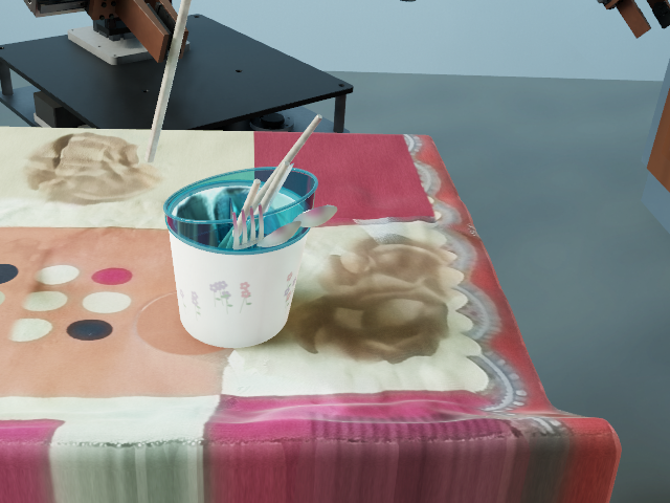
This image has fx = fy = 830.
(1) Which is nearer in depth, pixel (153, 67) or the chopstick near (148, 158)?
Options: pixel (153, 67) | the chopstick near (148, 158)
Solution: the chopstick near (148, 158)
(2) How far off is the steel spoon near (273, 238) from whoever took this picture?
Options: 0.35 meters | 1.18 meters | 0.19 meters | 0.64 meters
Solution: 0.64 meters
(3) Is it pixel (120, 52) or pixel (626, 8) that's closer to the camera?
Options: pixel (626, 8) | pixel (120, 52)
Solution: pixel (626, 8)
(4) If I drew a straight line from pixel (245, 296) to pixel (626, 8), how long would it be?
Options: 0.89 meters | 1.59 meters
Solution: 0.89 meters
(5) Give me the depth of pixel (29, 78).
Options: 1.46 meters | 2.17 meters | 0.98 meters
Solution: 1.46 meters
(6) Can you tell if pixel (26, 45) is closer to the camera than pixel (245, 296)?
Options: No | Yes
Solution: No
